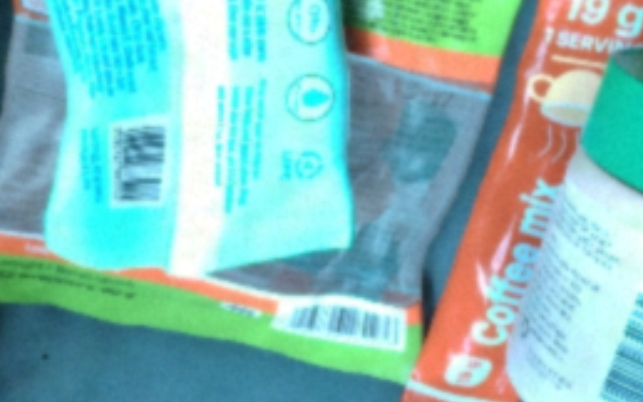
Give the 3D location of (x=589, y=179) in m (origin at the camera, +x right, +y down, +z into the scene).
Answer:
(0.059, -0.005, 0.248)

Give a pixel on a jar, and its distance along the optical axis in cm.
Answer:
[631,356], 24.2 cm

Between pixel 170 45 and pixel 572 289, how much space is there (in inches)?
4.20

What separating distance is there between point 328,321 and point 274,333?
0.060 feet

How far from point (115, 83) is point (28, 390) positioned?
5.16 inches

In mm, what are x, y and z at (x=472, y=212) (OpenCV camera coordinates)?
(40, 3, 295)

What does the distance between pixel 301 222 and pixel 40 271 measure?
8.0 cm

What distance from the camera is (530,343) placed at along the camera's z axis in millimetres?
264

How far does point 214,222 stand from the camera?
0.274 meters

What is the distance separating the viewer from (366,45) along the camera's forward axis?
0.907 feet

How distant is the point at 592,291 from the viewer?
246 millimetres

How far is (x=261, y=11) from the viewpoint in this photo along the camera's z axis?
250 mm

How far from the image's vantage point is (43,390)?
343mm

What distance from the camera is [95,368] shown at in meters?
0.337

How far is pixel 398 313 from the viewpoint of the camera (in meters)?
0.303
